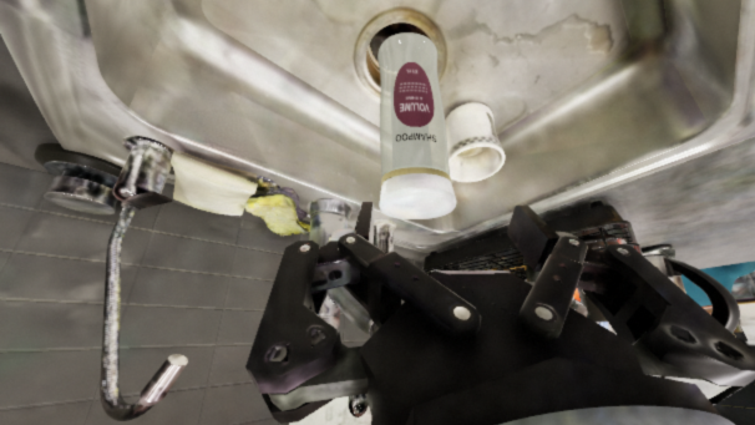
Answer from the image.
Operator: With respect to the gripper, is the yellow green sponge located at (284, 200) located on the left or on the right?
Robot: left
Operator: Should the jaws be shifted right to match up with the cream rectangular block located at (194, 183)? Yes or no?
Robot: no
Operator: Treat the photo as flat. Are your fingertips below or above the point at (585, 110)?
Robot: below
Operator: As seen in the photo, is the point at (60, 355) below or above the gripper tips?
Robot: below
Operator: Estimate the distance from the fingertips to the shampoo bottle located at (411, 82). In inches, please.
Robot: 6.3 inches
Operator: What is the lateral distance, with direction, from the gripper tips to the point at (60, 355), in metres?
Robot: left by 0.376 metres
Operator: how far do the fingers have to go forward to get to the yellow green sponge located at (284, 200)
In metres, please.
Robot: 0.157 metres
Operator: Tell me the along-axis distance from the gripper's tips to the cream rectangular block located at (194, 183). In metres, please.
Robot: 0.117 metres
